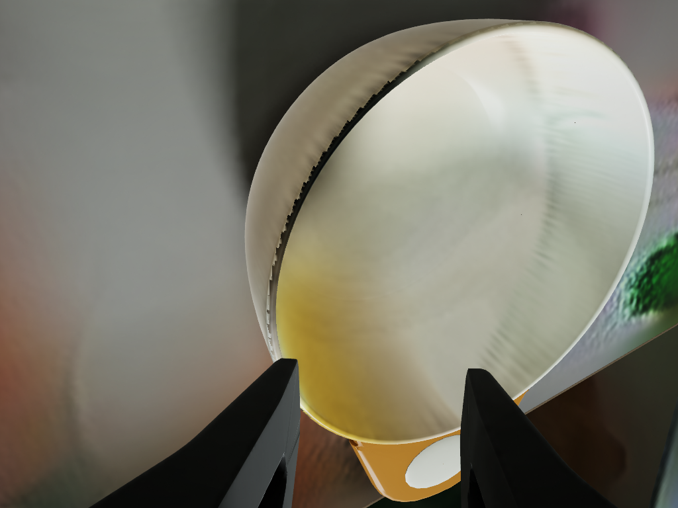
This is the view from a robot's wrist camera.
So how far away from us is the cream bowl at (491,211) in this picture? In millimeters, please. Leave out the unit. 228
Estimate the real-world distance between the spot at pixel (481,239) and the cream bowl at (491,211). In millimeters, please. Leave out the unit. 9
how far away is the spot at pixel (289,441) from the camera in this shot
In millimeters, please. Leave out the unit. 110
